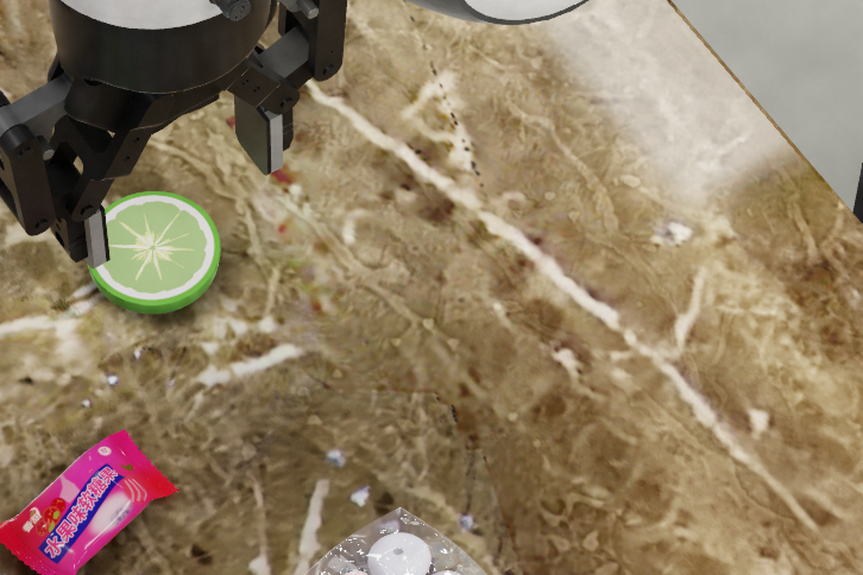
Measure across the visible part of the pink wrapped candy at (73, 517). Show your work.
Physical size ≈ 6.0 cm
Edge pixels: (22, 560), (146, 459)
Size in pixels = √((146 − 22)² + (560 − 459)²) = 160 px
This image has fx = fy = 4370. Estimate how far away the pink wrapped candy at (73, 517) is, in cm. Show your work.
Depth = focal length × physical size / size in pixels = 4370 × 6.0 / 160 = 163.9 cm
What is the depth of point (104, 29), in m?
1.434
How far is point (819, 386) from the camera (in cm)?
159.6
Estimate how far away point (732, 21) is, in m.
2.580
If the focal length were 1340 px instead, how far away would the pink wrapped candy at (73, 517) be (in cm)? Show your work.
Depth = focal length × physical size / size in pixels = 1340 × 6.0 / 160 = 50.2 cm
